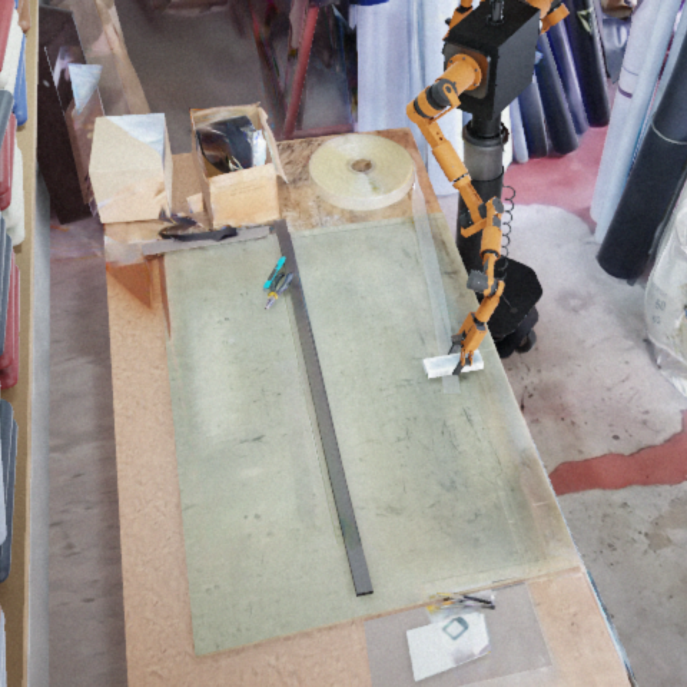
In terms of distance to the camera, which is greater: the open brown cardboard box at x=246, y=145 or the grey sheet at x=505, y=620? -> open brown cardboard box
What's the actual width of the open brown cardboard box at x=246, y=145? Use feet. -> 1.0
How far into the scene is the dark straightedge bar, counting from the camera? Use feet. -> 12.0
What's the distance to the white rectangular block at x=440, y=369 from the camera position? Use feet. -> 10.4
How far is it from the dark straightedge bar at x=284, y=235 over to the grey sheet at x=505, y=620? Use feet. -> 5.3
